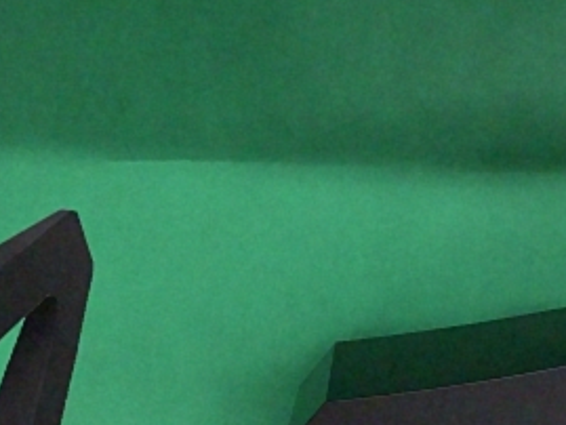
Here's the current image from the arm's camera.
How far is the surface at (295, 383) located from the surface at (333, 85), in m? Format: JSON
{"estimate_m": 0.447}

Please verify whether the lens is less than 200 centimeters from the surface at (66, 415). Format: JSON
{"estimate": true}

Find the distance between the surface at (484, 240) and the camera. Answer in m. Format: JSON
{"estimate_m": 0.948}

